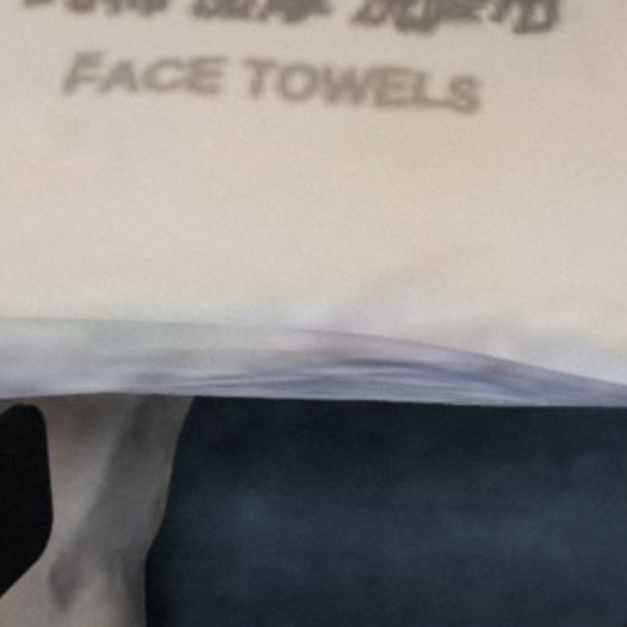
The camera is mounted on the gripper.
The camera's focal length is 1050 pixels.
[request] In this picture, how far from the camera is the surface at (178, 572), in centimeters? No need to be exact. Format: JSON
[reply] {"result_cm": 31}
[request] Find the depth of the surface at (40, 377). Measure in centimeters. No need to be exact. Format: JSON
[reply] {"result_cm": 13}
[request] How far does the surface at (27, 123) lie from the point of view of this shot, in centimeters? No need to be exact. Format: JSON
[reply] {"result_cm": 12}
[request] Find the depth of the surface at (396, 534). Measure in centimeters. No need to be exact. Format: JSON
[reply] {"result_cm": 31}
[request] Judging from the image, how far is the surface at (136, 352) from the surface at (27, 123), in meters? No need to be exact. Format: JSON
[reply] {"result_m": 0.03}
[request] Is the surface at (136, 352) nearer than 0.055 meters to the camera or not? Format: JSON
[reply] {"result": false}
